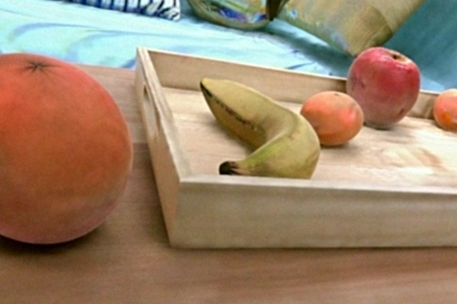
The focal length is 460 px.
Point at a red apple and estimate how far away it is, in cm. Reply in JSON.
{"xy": [393, 76], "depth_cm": 45.5}
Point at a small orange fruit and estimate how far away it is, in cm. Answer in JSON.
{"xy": [336, 122], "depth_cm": 37.6}
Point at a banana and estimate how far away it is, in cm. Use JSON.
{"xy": [244, 105], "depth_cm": 35.1}
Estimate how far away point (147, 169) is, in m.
0.29
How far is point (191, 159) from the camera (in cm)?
30.9
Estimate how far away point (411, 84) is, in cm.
46.1
